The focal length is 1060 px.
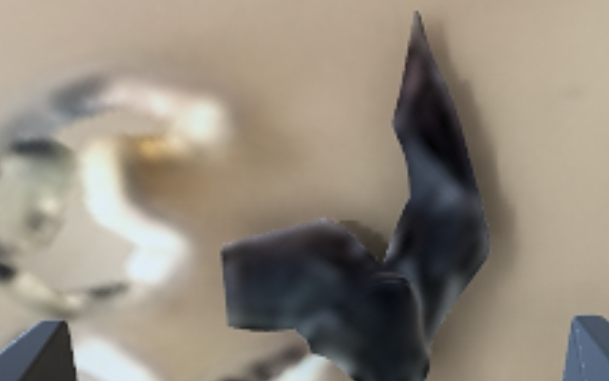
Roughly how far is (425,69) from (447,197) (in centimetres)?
1.8

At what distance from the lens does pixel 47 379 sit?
4.15 inches

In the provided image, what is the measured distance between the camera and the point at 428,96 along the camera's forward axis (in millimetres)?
130

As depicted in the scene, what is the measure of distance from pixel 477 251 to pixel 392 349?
0.02m

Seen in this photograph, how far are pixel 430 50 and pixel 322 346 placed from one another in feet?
0.14

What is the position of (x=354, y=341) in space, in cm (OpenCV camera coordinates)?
(0.7, 2.0, 14.3)

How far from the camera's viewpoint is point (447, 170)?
0.13m

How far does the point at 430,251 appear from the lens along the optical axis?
0.459ft

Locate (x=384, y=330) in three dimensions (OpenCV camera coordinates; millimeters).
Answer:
(11, 19, 141)

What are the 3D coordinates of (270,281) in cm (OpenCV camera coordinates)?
(-0.5, 1.2, 14.4)

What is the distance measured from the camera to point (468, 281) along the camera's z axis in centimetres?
14.3

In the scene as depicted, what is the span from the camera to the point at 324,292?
0.468ft

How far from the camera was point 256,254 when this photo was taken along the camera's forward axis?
0.465ft

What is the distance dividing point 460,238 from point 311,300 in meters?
0.02

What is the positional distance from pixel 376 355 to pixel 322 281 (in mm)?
13

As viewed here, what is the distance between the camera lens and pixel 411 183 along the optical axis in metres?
0.14

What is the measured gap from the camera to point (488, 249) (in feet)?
0.46
